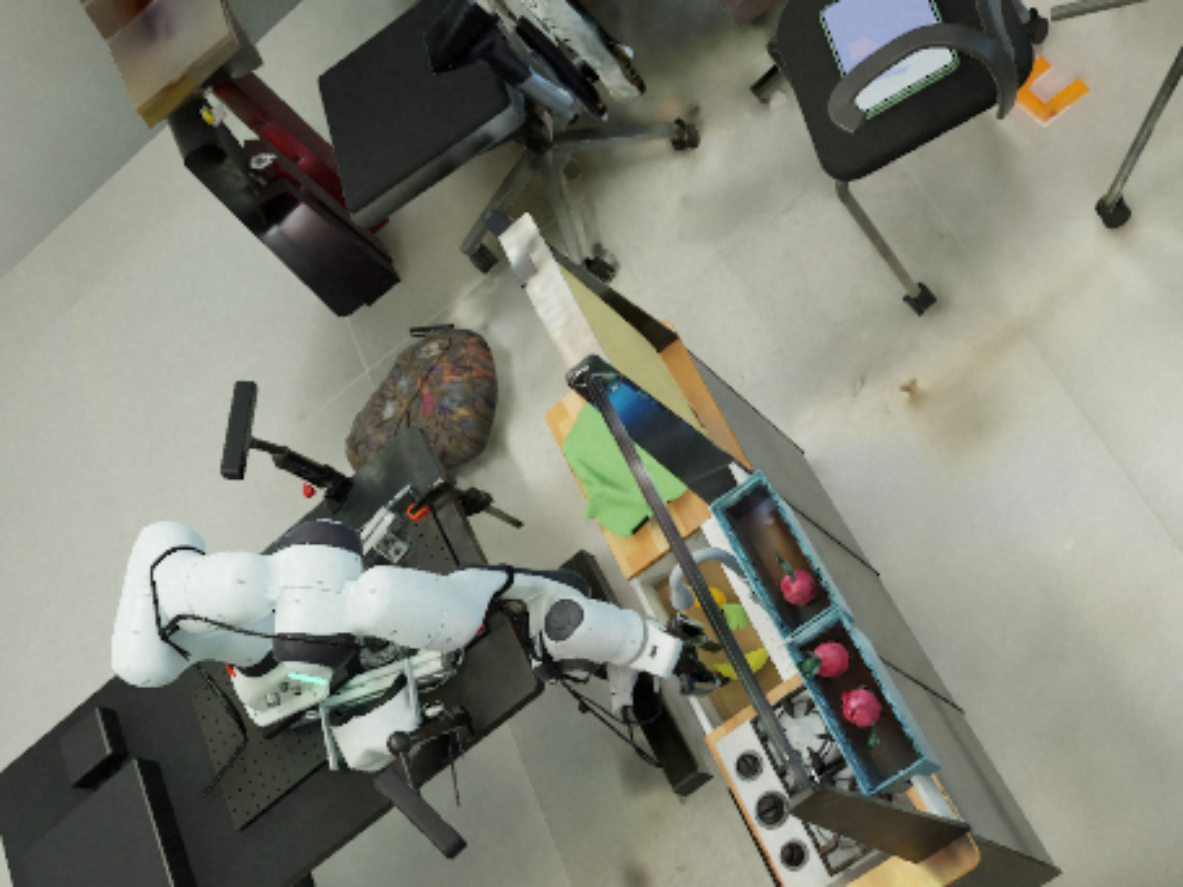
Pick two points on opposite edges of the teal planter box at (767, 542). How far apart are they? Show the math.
Real size: about 24.2 cm
Edges: (735, 488), (814, 622)
Size in pixels = sqrt((814 - 735)^2 + (622 - 488)^2) = 156 px
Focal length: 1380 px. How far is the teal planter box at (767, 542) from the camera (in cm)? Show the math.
Distance from the camera = focal length * real size / size in pixels = 1380 * 24.2 / 156 = 214.1 cm
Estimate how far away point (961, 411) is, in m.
2.802
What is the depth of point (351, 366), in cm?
367.2
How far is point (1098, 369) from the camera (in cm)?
268.7
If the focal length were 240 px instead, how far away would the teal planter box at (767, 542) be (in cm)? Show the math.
Distance from the camera = focal length * real size / size in pixels = 240 * 24.2 / 156 = 37.2 cm
